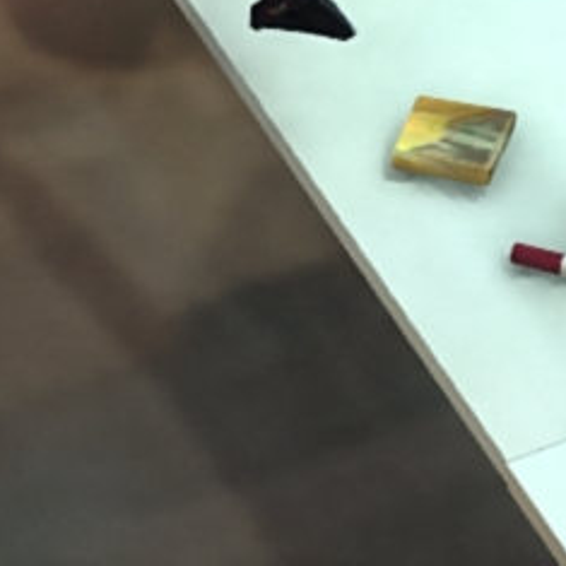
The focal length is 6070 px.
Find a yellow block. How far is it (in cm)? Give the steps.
Location: (456, 126)
Edge pixels: (402, 130), (505, 150)
Apparent span = sqrt((505 - 402)^2 + (150 - 130)^2) = 105 px
Actual span ≈ 7.8 cm
Distance from the camera = focal length * actual span / apparent span = 6070 * 7.8 / 105 = 450.9 cm
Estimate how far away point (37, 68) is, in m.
5.62
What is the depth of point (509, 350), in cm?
424.6
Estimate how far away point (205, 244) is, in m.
5.43
